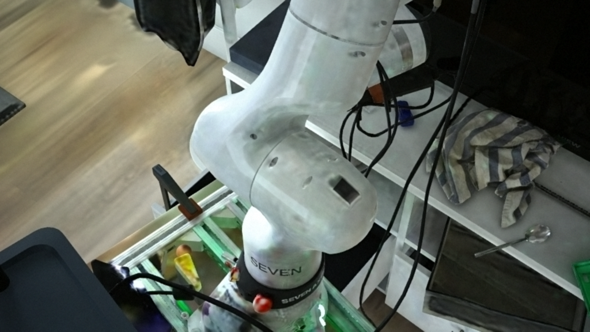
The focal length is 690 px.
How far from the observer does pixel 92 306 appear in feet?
3.13

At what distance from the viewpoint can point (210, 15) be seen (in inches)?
73.21

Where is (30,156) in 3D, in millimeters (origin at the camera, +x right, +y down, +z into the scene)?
(-862, -31, 2239)

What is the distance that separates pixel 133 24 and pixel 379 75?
179.5 cm

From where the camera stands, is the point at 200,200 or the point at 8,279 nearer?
the point at 8,279

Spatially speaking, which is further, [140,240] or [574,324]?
[574,324]

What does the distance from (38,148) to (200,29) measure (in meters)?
0.84

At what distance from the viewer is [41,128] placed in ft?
7.58

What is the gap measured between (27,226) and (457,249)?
1288 mm

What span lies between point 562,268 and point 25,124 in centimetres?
178.1

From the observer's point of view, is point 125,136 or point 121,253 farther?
point 125,136

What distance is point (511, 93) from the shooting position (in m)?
1.43

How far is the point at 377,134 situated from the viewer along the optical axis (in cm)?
129.9

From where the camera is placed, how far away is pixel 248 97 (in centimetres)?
77.2

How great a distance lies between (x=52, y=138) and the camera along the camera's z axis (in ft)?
7.49

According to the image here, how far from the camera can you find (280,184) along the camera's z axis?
76.4cm

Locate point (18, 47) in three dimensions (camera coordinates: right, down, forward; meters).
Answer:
(-1.027, -0.440, 2.551)
